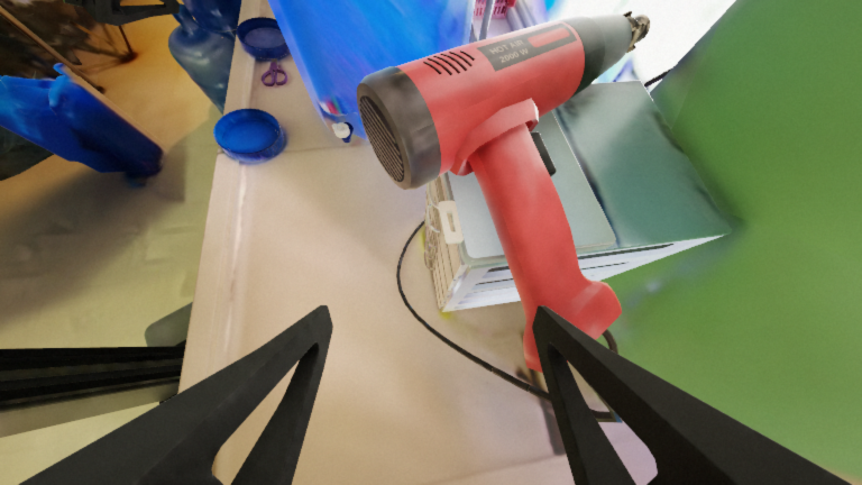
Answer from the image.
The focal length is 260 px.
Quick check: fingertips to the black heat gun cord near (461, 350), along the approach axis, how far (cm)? 10.1 centimetres
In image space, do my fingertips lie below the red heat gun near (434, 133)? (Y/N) Y
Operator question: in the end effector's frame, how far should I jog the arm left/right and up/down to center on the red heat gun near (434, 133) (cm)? 0.1 centimetres right, 6.3 centimetres up
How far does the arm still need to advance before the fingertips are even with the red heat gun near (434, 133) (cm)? 7.4 centimetres
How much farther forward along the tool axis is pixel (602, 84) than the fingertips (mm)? 227 millimetres
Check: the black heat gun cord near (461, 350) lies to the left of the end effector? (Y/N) N
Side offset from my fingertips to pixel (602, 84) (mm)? 171 millimetres right
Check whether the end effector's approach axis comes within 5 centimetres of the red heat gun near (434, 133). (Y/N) N
